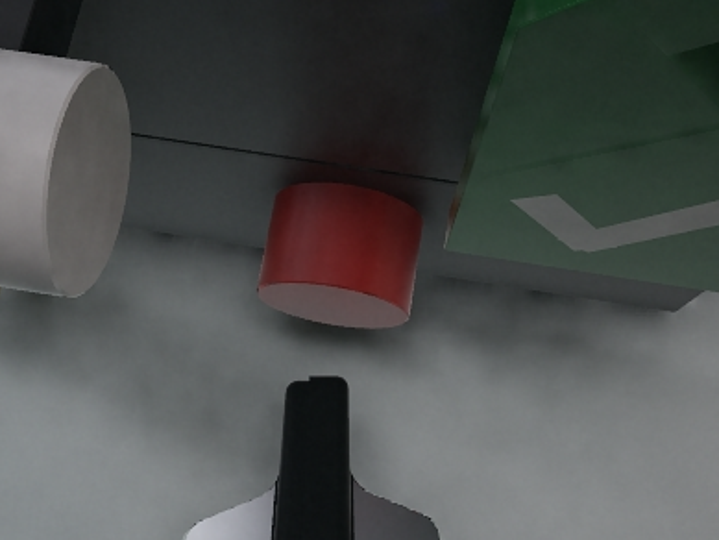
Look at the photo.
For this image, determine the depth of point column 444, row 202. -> 14.4 cm
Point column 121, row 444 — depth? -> 17.4 cm
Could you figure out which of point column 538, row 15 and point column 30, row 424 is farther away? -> Point column 30, row 424
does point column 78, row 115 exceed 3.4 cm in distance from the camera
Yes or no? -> Yes
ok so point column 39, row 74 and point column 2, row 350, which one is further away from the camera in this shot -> Point column 2, row 350
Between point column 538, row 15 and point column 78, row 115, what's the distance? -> 4.0 cm
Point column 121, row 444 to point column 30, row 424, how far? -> 1.8 cm
